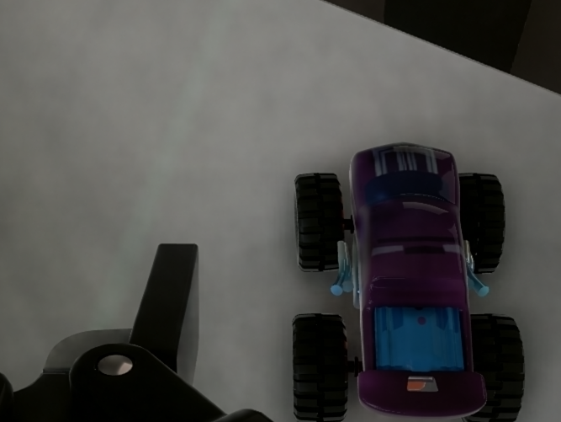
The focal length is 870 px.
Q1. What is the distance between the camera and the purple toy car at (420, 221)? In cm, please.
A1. 19.0

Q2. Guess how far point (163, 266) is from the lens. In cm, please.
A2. 14.2

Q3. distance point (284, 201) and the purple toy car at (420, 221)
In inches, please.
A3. 2.7

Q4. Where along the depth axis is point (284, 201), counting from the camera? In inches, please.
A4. 9.9

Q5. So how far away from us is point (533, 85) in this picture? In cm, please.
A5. 26.9

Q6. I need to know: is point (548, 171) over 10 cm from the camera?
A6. yes

